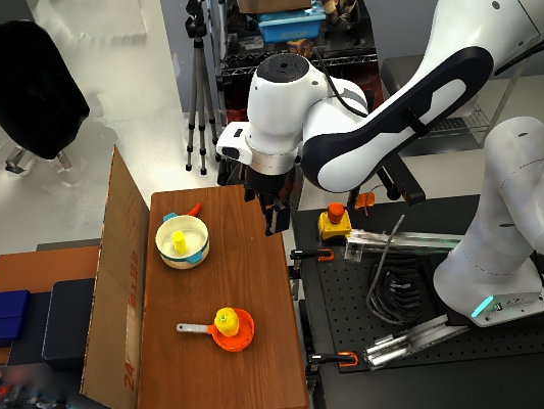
[request] Measure the yellow bell pepper at x=228, y=321 to the blue plastic tray at x=295, y=27, straight line. In cm, please.
[reply] About 98.3cm.
[request] How far is pixel x=371, y=86 beyond the yellow bell pepper at x=228, y=321 as seen from the camera in cm?
[reply] About 79.2cm.
[request] Pixel x=137, y=251 — depth in cm?
[reply] About 108.1cm.
[request] Need the farther of the black cable at x=405, y=315 and the blue plastic tray at x=295, y=27 from the camera.
[reply] The blue plastic tray.
[request] How far does pixel x=94, y=147 lie from the point of view of this shot in cm?
[reply] About 216.2cm.
[request] Along the viewing direction, how far away is pixel x=277, y=257 in cm?
[reply] About 104.8cm.
[request] Find the depth of the orange pan at x=241, y=341. In cm, please.
[reply] About 91.6cm.
